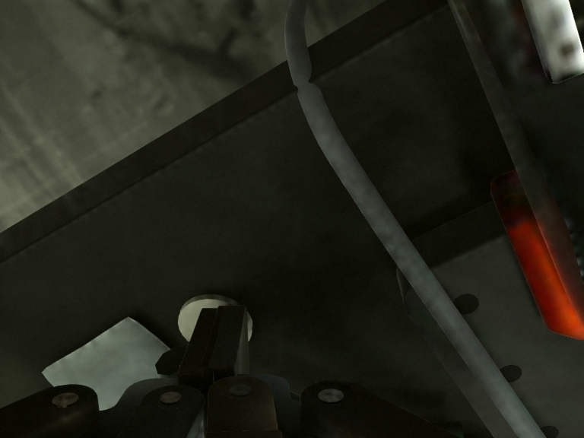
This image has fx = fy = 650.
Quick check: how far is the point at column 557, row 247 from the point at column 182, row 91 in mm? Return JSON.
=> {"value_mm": 846}
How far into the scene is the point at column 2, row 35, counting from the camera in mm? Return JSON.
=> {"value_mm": 868}
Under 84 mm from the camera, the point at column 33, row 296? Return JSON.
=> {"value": false}
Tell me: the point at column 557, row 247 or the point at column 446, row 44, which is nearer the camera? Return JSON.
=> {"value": "point at column 557, row 247"}
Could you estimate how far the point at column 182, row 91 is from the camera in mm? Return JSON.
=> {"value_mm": 915}
